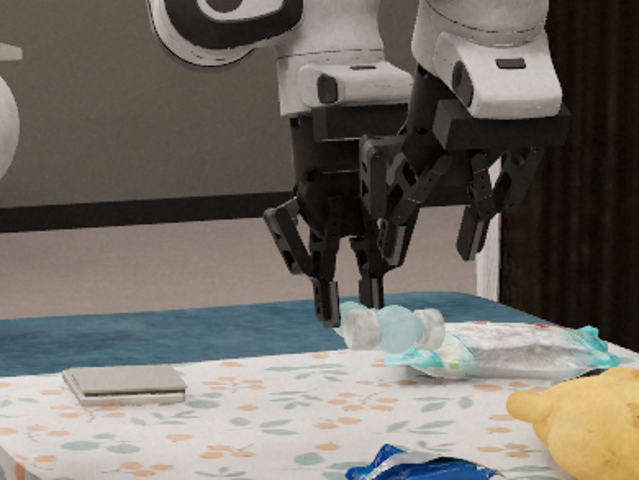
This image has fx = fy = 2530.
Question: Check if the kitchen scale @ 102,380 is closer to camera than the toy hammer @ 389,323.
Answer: Nope.

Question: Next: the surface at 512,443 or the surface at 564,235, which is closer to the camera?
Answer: The surface at 512,443.

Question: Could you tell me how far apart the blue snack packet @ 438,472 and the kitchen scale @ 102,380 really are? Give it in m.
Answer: About 0.45 meters.

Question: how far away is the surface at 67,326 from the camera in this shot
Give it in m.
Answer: About 2.70 meters.

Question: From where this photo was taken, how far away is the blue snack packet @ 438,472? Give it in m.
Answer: About 2.02 meters.

